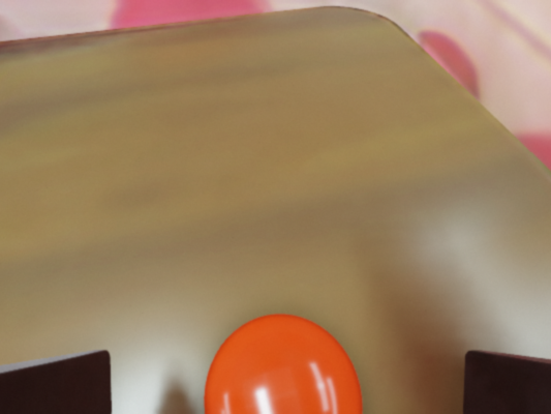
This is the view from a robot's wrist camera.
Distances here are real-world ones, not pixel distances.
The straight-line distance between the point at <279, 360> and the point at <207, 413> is 2.1 centimeters.
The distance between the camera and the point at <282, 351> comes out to 8.4 centimeters.
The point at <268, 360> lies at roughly 8.2 centimeters from the camera.
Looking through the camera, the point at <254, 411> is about 7.5 centimeters away.
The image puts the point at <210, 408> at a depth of 7.9 centimeters.
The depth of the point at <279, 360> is 8.2 centimeters.
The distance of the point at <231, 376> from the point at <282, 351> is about 1.4 centimeters.
